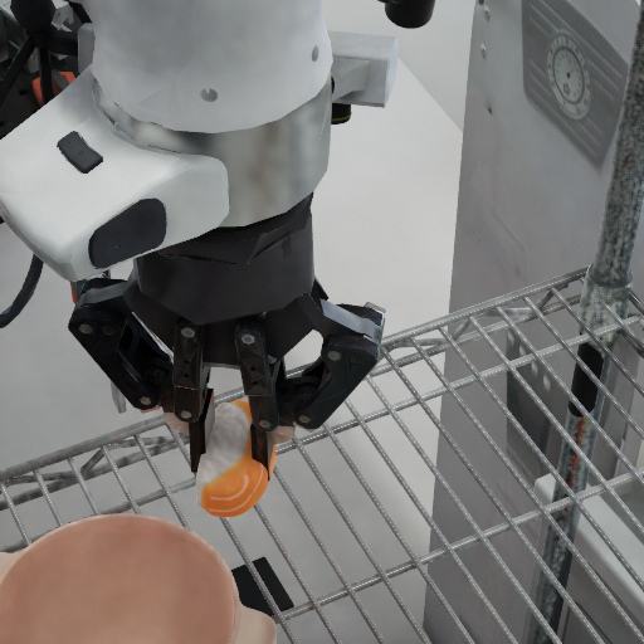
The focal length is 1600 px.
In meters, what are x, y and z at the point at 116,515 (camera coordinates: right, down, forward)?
(-0.103, 0.097, 0.799)

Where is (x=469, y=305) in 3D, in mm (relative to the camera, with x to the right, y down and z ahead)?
(123, -14, 1324)

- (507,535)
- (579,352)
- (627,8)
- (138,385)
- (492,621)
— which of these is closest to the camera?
(138,385)

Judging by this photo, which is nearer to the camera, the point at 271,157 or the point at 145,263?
the point at 271,157

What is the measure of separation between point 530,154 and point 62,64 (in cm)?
33.6

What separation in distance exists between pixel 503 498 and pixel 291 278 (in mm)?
780

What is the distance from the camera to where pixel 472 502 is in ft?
4.757

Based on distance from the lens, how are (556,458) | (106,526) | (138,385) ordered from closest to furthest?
1. (138,385)
2. (106,526)
3. (556,458)

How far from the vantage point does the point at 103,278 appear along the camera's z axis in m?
0.695

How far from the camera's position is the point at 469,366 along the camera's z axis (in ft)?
3.129

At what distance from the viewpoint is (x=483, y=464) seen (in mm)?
1398

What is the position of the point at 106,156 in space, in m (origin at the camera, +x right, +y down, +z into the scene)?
(-0.077, -0.059, 0.571)

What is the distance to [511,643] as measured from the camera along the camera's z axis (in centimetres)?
81.3

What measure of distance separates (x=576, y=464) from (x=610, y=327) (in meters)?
0.158

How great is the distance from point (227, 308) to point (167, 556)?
0.729 feet

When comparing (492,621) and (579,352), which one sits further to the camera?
(492,621)

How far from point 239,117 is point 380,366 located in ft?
1.451

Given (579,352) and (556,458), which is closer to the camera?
(579,352)

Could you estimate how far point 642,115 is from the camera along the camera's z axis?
0.895m

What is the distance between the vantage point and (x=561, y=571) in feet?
3.920

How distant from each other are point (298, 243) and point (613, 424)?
0.572 meters

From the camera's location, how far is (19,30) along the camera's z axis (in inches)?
41.39

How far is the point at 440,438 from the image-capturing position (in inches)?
58.09
